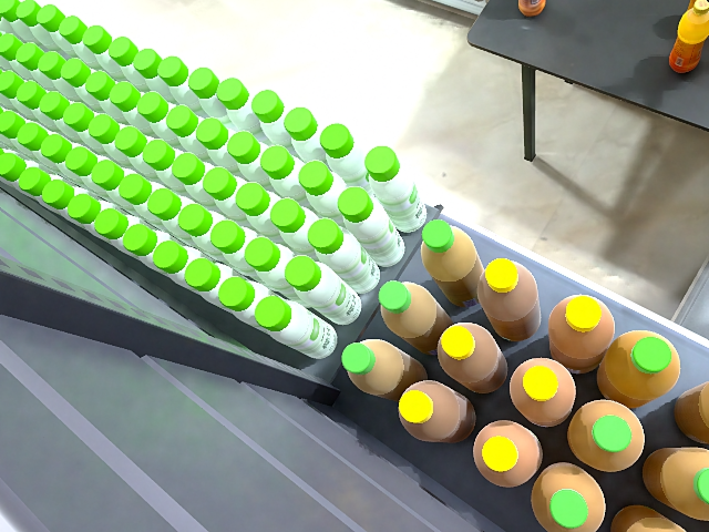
- further back: the tea bottle @ (x=645, y=370) or the surface at (x=553, y=226): The surface at (x=553, y=226)
- measured depth of the yellow capped drink bottle @ (x=504, y=286): 0.6 m
- the surface at (x=451, y=113) to the tea bottle @ (x=645, y=370) dist: 2.0 m
- lens-to-surface at (x=667, y=144) distance: 2.2 m
- camera depth of the surface at (x=94, y=325): 0.4 m
- the surface at (x=526, y=175) z distance from camera: 2.3 m
- the surface at (x=496, y=100) z-depth: 2.4 m
